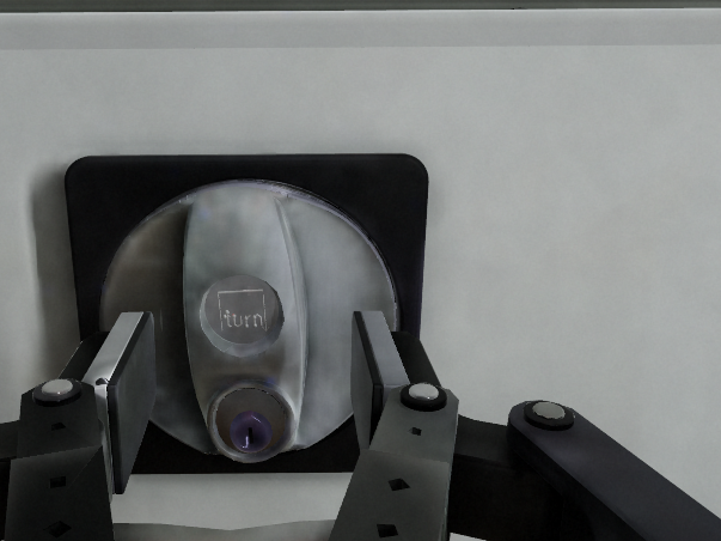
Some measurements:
Is the surface at (706, 505) located more distant from the camera compared to the surface at (181, 5)? yes
Judging by depth only, is the surface at (360, 41) nearer to the viewer than the surface at (224, 474)? yes
camera to the surface at (659, 194) distance pls
Spell it out. one hundred eighty-eight millimetres
Is distance camera to the surface at (261, 341) smaller than 130 millimetres? no
How far is the surface at (710, 157) from me, looking through this camera? Spell it out. one hundred eighty-six millimetres
